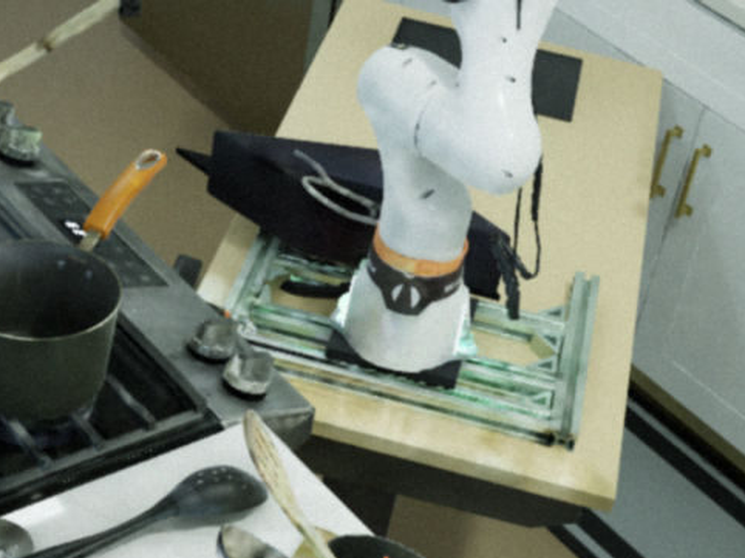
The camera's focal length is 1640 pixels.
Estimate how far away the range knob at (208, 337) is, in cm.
185.9
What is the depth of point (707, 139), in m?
2.951
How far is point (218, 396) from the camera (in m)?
1.755
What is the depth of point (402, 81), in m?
1.920
